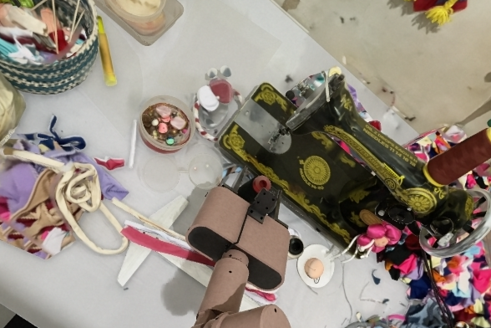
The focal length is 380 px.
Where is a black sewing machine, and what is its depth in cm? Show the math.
Location: (318, 182)
Edges: (254, 91), (456, 254)
Span in pixels = √((456 − 254)² + (254 − 91)²) = 260 px
Real span ≈ 48.5 cm
Distance from the camera = focal length × real span / span in pixels = 380 × 48.5 / 260 = 70.9 cm
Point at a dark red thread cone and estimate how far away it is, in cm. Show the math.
Location: (464, 150)
Edges: (459, 143), (474, 168)
Span in pixels = √((474 − 459)² + (168 − 143)²) = 29 px
Real span ≈ 4.3 cm
Distance from the camera = focal length × real span / span in pixels = 380 × 4.3 / 29 = 56.3 cm
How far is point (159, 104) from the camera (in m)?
0.731
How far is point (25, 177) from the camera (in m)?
0.586
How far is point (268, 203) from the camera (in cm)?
55.7
